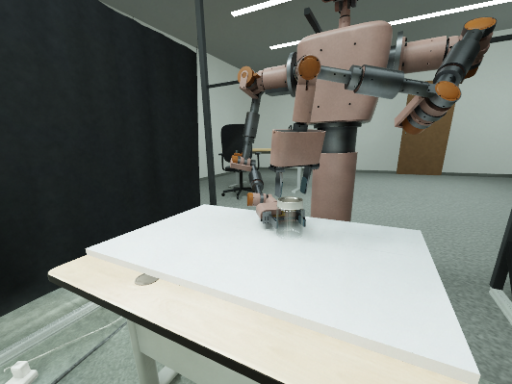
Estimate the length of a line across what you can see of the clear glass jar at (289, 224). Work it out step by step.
True span ~ 8.3 cm
Edges: (289, 210), (289, 239)
Apparent span = 239 - 210 = 29 px
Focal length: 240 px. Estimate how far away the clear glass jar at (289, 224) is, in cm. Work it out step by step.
Distance from the camera = focal length * true span / apparent span = 240 * 8.3 / 29 = 68.7 cm
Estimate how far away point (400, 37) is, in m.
0.76
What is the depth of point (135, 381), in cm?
90.1
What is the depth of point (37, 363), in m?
0.99
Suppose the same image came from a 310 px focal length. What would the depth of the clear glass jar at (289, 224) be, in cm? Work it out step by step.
Distance from the camera = focal length * true span / apparent span = 310 * 8.3 / 29 = 88.7 cm
